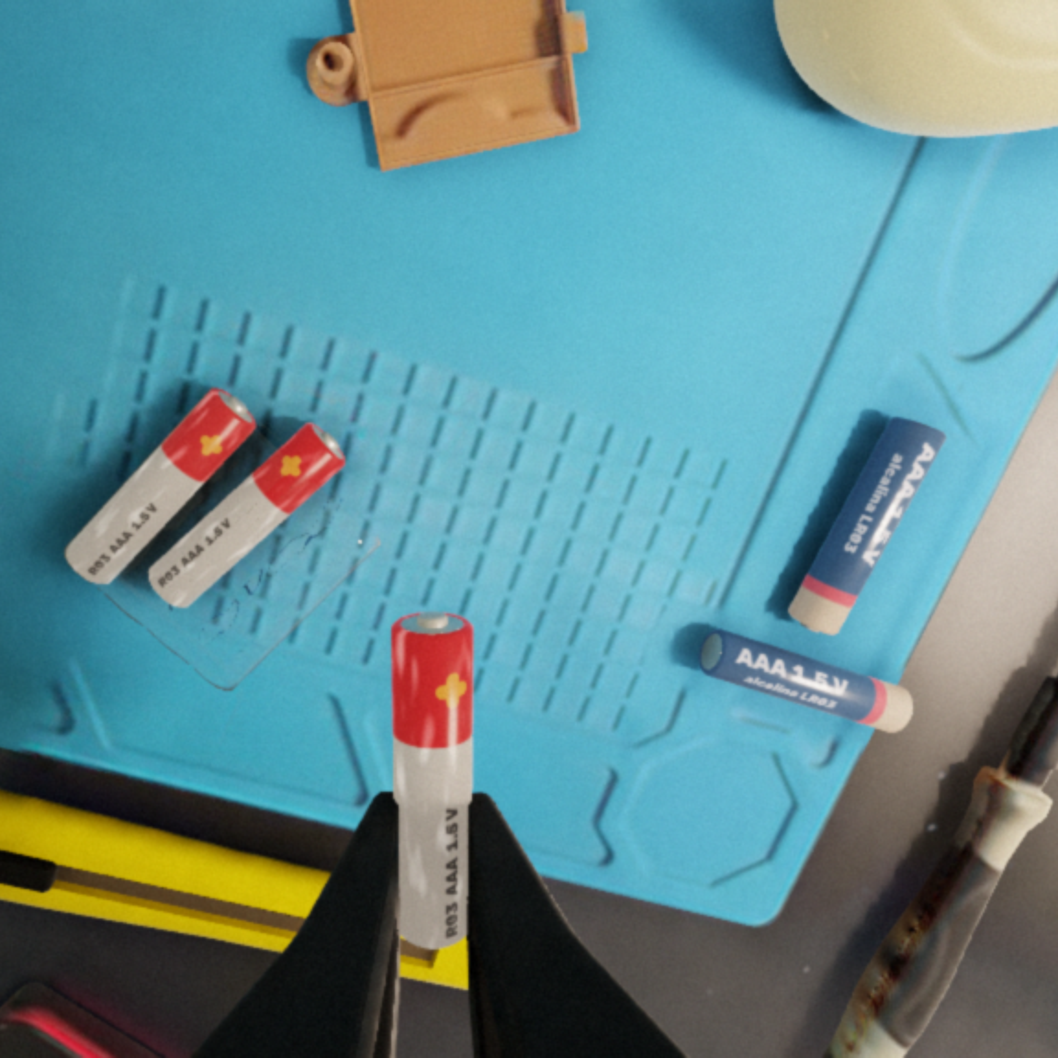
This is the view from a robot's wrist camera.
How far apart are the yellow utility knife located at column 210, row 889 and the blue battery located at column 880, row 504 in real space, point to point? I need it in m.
0.156
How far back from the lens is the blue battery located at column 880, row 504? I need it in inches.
5.7
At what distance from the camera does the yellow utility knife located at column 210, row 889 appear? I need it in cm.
16.5
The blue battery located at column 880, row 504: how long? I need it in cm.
4.3
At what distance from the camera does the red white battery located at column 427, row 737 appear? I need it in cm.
9.5
